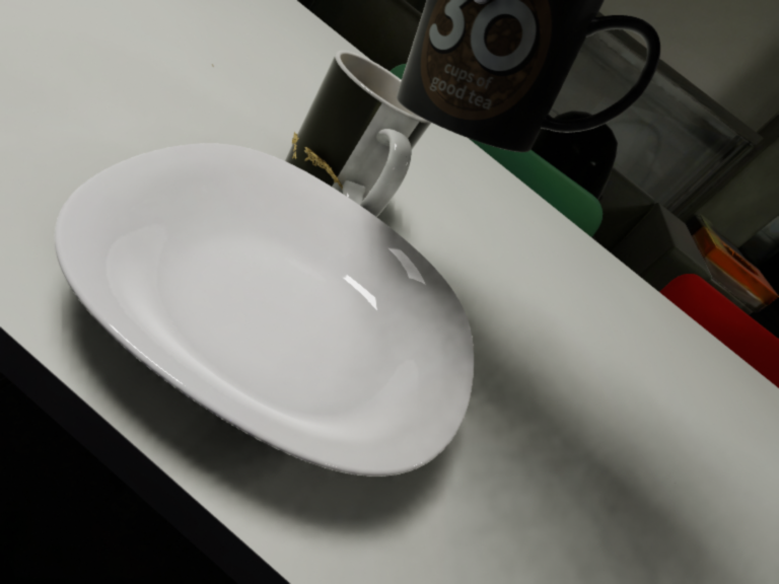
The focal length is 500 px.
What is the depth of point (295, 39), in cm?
69.3
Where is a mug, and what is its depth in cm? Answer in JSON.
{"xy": [495, 56], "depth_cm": 24.8}
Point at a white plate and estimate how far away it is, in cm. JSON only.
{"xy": [232, 299], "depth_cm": 27.2}
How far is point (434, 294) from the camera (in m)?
0.335
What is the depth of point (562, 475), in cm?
33.2
